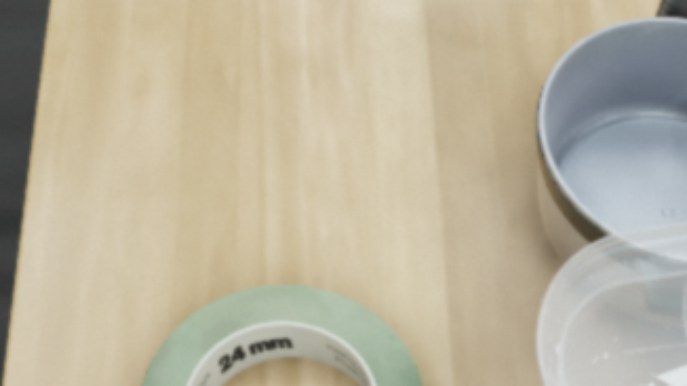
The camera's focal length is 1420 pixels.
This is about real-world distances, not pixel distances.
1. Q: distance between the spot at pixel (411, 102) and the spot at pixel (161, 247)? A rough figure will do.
14cm
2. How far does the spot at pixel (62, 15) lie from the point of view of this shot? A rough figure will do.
69cm
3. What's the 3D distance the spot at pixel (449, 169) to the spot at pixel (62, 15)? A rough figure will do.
21cm
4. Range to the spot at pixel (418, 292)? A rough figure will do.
60cm
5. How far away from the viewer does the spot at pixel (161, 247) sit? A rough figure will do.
61cm
